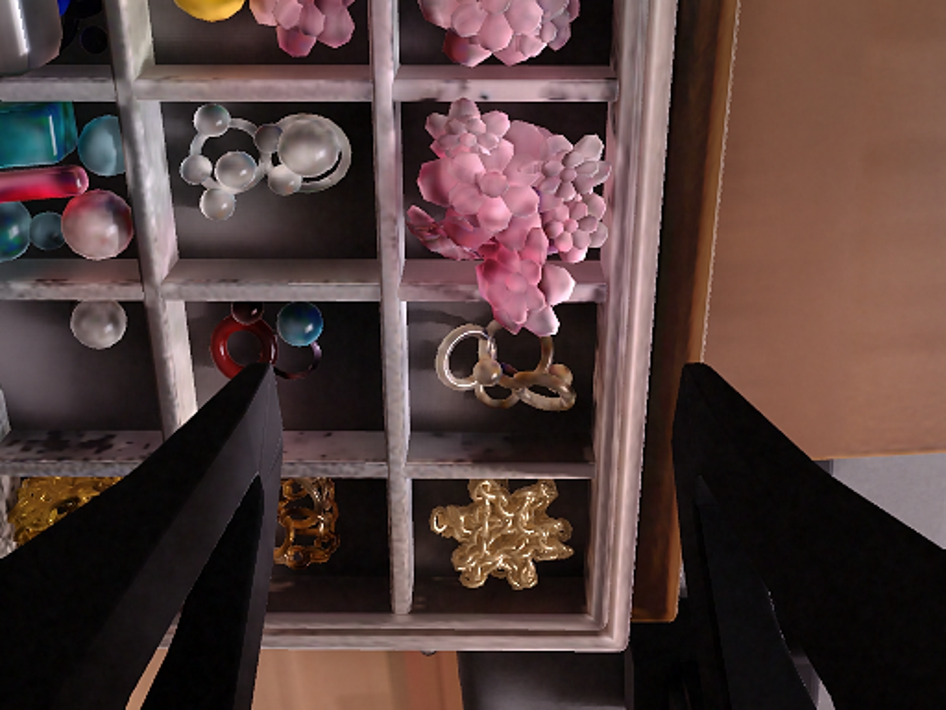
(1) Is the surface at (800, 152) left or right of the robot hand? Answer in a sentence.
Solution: The surface at (800, 152) is positioned to the gripper's right.
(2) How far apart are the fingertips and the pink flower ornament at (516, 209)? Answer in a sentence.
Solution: Measured from the fingertips, the pink flower ornament at (516, 209) is 8.9cm away.
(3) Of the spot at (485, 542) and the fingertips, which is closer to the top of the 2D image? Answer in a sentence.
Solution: The fingertips are closer to the top edge than the spot at (485, 542).
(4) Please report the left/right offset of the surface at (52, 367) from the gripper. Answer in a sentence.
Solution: Lining my fingers up with the surface at (52, 367) takes a sideways move of 10.5cm left.
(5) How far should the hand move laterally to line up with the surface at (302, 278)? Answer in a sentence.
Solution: The lateral offset of the surface at (302, 278) from the gripper fingertips is 3.9cm left.
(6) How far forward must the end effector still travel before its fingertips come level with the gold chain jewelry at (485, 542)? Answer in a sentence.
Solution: The forward offset of the gold chain jewelry at (485, 542) from the gripper's fingertips along the gripper's axis is 7.5cm.
